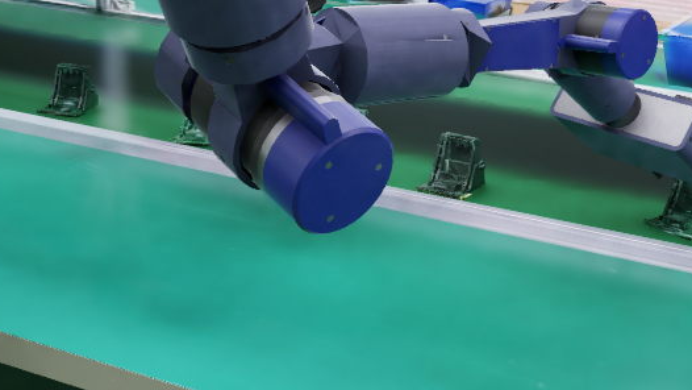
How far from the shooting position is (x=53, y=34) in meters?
1.885

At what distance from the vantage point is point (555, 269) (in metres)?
0.987

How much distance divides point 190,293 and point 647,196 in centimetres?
53.9

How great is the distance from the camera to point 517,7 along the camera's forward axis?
217.2 centimetres

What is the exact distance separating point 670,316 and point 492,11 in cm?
143.8

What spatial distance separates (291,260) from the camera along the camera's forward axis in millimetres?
982

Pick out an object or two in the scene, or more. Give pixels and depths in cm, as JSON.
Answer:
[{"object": "black l-shaped component", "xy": [453, 157], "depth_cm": 119.3}]

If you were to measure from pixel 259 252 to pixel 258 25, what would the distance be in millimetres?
499

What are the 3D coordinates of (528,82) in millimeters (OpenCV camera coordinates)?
(280, -173, 1704)

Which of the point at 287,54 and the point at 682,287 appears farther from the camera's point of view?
the point at 682,287

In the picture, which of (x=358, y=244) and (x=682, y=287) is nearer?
(x=682, y=287)

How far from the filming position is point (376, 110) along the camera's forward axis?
1.500m

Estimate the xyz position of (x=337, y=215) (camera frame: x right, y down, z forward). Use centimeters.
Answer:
(-0.4, 1.1, 58.7)

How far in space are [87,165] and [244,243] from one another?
283 millimetres

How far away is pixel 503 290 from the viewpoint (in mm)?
938

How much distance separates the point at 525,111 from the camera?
152.9 centimetres

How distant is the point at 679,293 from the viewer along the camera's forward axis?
94.7 cm

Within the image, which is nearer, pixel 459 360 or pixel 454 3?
pixel 459 360
